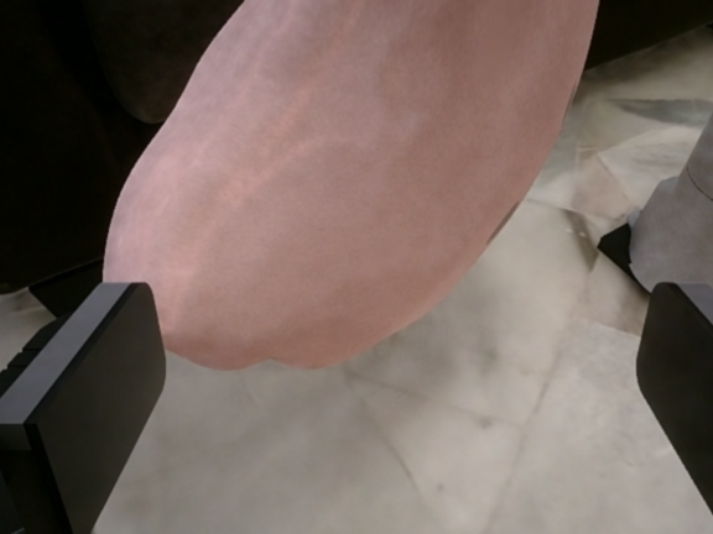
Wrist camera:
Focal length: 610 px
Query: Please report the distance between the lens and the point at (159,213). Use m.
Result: 0.23 metres
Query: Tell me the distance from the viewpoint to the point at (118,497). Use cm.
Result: 57 centimetres
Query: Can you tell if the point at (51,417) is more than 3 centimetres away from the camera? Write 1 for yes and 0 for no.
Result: 1
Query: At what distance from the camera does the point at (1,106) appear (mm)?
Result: 487 millimetres
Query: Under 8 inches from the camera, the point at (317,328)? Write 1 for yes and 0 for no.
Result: 0
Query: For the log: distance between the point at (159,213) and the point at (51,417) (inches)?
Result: 7 inches
